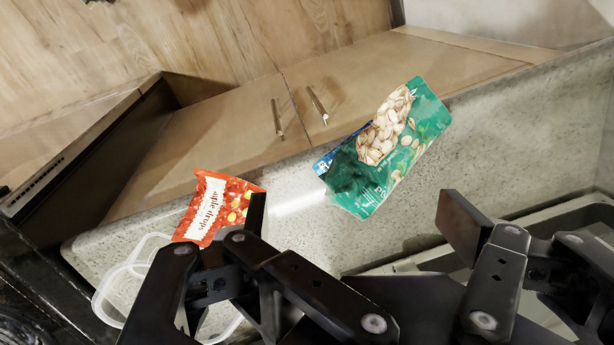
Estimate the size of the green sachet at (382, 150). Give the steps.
Real span ≈ 19.3 cm
Edge pixels: (333, 204), (435, 94)
Span in pixels = sqrt((435 - 333)^2 + (204 - 94)^2) = 150 px
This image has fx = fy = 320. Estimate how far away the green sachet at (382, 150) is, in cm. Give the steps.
Distance from the camera = focal length * real span / span in pixels = 320 * 19.3 / 150 = 41.2 cm
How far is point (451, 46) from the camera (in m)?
0.757
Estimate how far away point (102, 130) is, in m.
0.682
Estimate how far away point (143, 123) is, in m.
0.871
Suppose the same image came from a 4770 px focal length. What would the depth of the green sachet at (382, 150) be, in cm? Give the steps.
Distance from the camera = focal length * real span / span in pixels = 4770 * 19.3 / 150 = 613.7 cm
